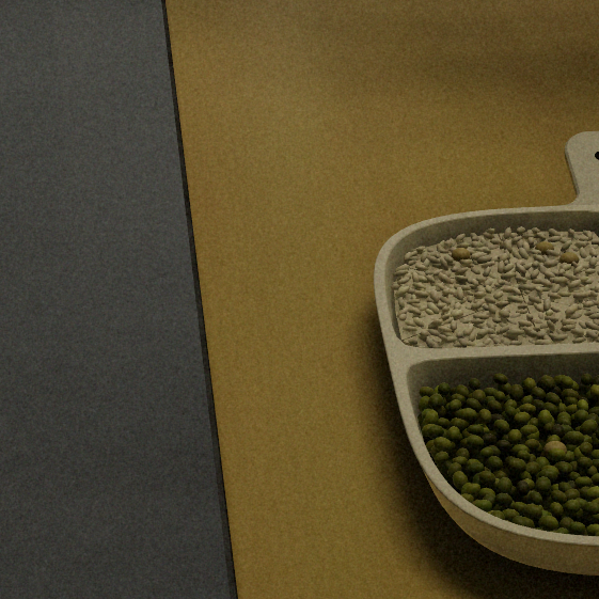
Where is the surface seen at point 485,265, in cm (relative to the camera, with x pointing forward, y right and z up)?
(44.3, 5.5, 1.0)

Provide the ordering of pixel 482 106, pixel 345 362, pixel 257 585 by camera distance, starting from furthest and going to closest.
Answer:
pixel 482 106
pixel 345 362
pixel 257 585

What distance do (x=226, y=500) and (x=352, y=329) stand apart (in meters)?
0.09

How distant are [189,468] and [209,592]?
18.7 cm

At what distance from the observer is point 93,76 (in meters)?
2.40

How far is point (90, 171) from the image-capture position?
82.87 inches

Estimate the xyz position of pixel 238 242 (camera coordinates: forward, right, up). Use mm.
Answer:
(487, -20, 18)

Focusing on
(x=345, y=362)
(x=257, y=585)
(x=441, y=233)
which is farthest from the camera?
(x=441, y=233)

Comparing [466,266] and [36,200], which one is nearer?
[466,266]

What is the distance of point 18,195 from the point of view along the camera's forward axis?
204.0cm

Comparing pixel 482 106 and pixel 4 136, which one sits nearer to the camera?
pixel 482 106

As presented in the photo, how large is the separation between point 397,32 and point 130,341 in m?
1.12

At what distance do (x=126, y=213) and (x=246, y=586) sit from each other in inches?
66.00

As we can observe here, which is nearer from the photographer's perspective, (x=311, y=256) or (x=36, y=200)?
(x=311, y=256)

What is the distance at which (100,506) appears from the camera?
146.9 cm

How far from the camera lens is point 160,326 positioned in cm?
175.5

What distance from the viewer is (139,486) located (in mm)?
1497

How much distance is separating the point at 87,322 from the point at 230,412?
137.5 centimetres

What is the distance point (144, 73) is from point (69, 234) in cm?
54.4

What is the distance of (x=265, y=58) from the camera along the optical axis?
2.042 ft

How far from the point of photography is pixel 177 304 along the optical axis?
5.893 ft

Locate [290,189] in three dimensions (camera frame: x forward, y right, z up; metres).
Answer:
(0.520, -0.003, 0.038)

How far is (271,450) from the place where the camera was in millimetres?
391
